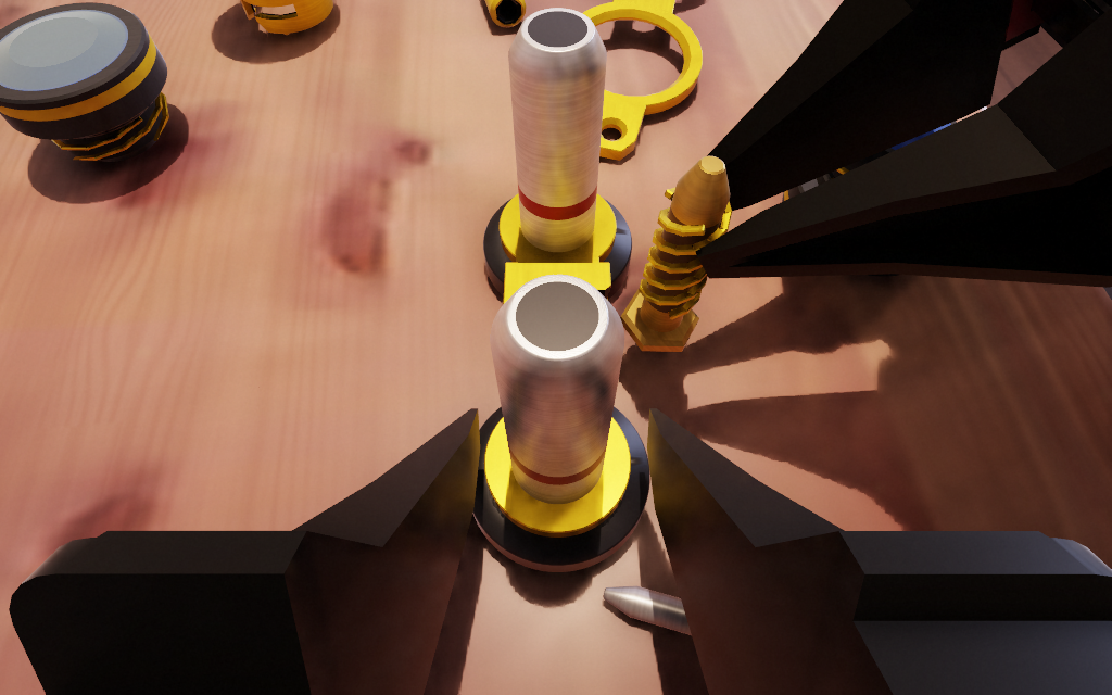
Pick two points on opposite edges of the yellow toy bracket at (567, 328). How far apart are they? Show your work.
Actual size: about 12.4 cm
Opposite edges: (558, 572), (580, 13)
Size in the image = sqrt((580 - 558)^2 + (572 - 13)^2) = 559 px
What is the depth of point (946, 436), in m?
0.172
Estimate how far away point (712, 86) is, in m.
0.247
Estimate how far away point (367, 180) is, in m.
0.221
